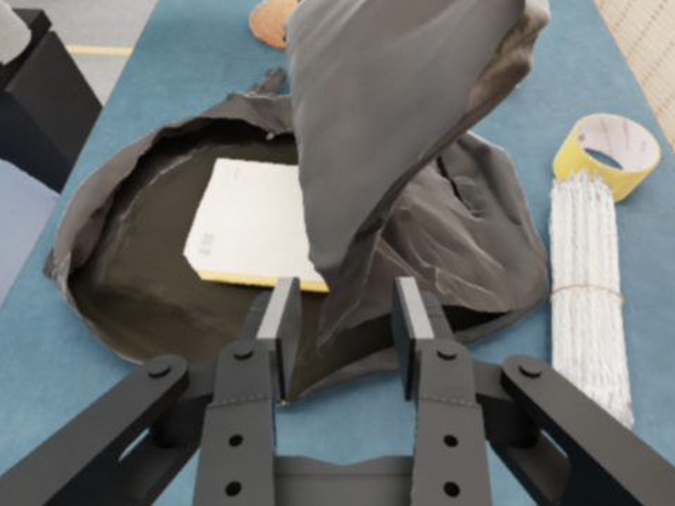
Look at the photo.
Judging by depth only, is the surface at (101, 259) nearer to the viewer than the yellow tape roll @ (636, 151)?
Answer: Yes
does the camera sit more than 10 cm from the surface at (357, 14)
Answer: Yes
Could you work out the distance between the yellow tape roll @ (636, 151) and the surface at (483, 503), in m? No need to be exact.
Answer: 0.50
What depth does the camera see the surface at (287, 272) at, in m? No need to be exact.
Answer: 0.37
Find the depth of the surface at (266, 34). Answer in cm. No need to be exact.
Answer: 58
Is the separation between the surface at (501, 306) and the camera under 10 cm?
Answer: No
